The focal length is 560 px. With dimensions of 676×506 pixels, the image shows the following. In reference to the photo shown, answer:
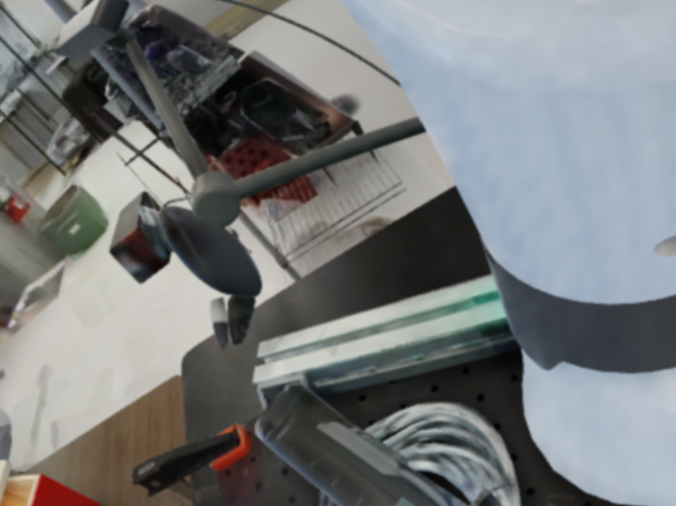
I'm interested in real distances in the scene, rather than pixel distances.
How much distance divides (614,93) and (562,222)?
0.134 feet

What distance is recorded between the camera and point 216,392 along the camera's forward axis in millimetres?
499

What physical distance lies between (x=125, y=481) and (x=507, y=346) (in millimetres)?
466

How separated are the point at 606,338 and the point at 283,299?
0.404m

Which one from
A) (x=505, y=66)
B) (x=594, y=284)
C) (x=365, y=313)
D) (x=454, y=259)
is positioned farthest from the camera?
(x=454, y=259)

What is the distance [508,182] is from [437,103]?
26 mm

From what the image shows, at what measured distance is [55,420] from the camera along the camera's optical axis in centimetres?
206.5

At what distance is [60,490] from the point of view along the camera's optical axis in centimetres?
51.7

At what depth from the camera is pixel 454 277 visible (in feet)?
1.470

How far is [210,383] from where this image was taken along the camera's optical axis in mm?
512

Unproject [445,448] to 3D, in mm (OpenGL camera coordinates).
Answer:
(65, -115, -315)

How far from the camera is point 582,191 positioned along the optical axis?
12.2 cm

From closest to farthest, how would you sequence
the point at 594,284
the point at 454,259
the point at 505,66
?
the point at 505,66 < the point at 594,284 < the point at 454,259

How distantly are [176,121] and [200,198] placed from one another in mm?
108

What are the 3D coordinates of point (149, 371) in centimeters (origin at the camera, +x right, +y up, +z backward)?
(-69.3, -42.4, -193.9)

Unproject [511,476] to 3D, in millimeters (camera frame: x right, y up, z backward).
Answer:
(103, -127, -295)

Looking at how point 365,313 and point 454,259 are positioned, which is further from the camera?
point 454,259

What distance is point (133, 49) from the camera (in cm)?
53.0

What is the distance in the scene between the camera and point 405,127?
44.5 centimetres

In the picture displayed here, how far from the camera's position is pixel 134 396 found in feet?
6.185

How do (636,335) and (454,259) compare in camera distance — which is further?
(454,259)

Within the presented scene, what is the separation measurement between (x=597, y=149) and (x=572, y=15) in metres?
0.030
